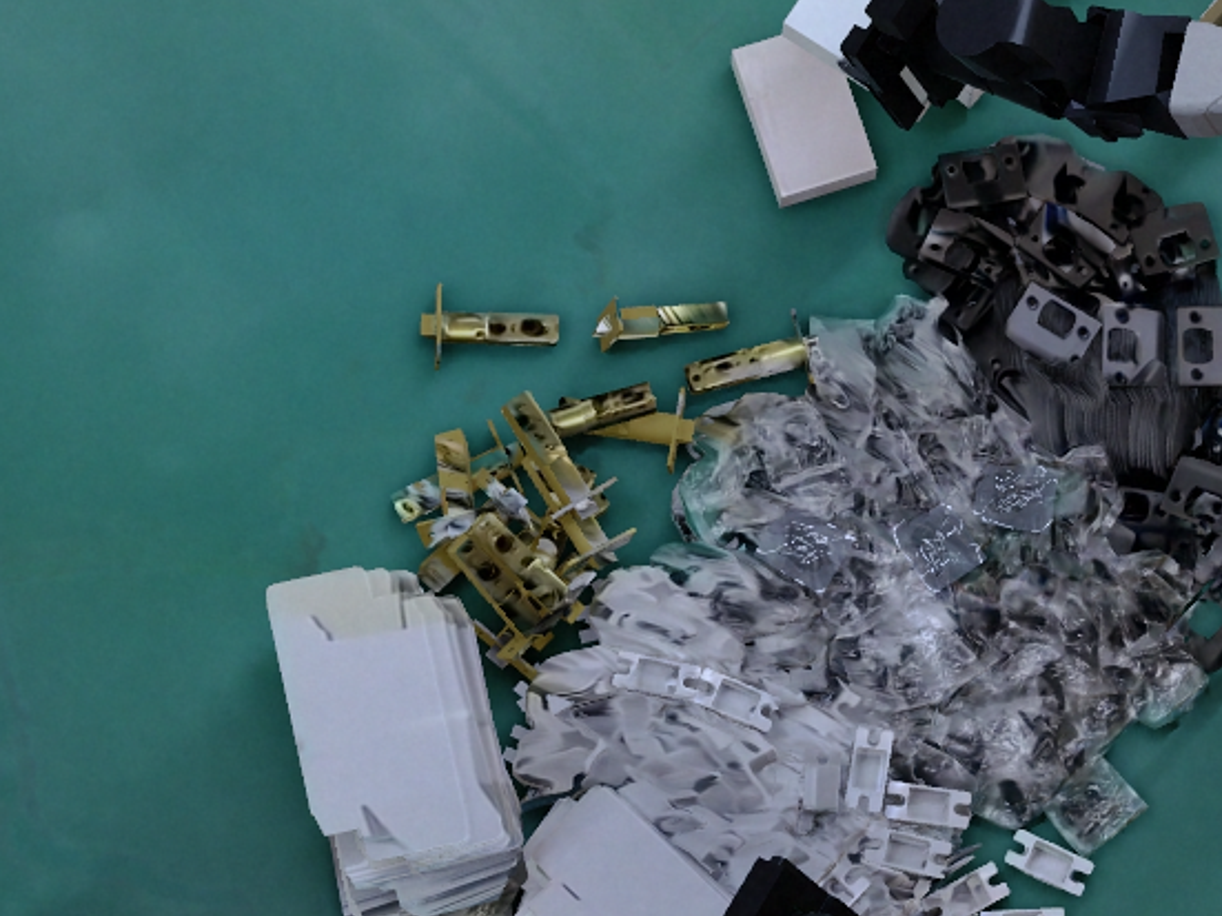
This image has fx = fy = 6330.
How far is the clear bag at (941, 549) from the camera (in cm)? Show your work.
Actual span ≈ 5.1 cm
Edges: (918, 517), (960, 577)
Span in pixels = sqrt((960 - 918)^2 + (577 - 517)^2) = 73 px
Depth = focal length * actual span / span in pixels = 6330 * 5.1 / 73 = 442.2 cm
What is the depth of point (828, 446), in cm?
436.2
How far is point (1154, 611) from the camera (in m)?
4.363
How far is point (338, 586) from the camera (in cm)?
427.2
